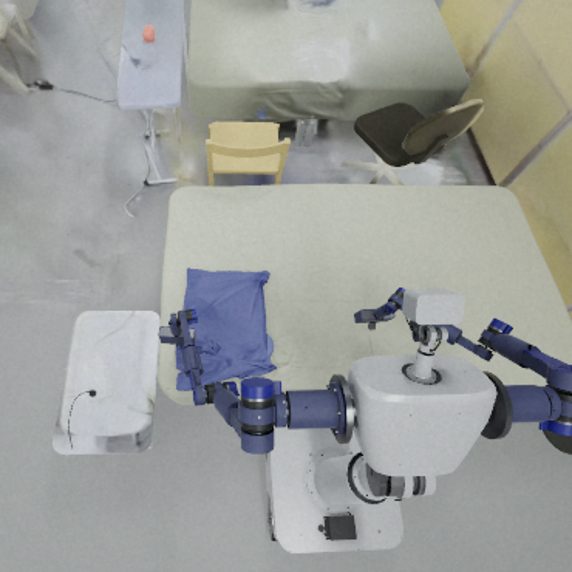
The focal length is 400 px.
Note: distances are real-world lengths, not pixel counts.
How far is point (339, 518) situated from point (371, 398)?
1044 mm

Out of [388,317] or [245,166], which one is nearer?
[388,317]

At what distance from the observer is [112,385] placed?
1832 millimetres

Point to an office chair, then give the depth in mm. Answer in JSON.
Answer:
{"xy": [393, 144], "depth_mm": 2681}

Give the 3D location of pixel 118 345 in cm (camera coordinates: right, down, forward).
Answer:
(-83.1, 29.6, 192.2)

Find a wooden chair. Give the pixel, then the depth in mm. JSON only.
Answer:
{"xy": [255, 144], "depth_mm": 2563}

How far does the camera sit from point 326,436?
1889 millimetres

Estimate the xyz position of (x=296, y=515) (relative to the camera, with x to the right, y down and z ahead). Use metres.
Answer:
(0.040, 0.973, 1.723)

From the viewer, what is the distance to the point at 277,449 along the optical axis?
6.008 feet

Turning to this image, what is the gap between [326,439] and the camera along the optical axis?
1.882 m

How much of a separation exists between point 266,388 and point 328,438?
1.057 metres

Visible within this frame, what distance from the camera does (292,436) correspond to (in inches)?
73.46

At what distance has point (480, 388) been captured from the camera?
982mm

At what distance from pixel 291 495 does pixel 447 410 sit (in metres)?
1.067

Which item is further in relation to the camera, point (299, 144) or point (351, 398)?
point (299, 144)

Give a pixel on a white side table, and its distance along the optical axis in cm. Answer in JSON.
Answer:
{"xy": [129, 429], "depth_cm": 175.9}

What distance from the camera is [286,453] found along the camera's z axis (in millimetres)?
1828

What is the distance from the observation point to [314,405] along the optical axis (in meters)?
0.980

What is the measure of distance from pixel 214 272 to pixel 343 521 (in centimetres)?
124.2

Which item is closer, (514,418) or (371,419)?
(371,419)
